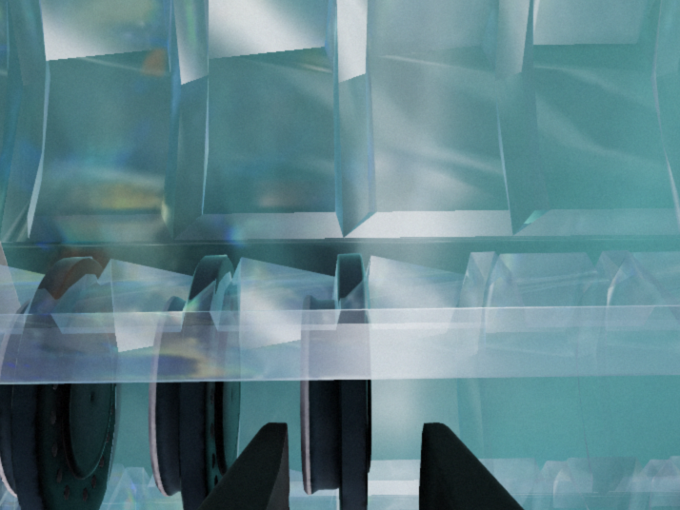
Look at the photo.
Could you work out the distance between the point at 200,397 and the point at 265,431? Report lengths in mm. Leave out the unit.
10
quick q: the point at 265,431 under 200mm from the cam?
yes
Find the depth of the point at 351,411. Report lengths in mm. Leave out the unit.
111
